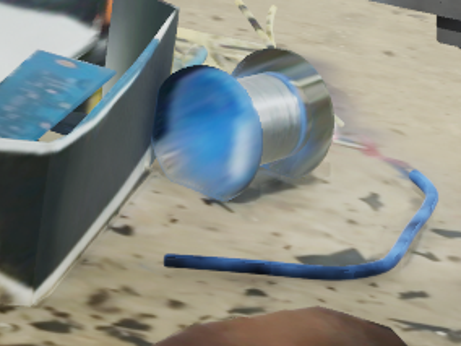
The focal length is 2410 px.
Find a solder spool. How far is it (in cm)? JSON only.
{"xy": [208, 130], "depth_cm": 90.2}
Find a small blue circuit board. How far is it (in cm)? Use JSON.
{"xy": [36, 106], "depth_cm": 85.2}
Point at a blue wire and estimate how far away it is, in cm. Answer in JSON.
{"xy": [366, 270], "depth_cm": 85.1}
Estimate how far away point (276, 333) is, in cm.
77.8
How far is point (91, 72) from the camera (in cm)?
89.9
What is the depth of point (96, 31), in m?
0.96
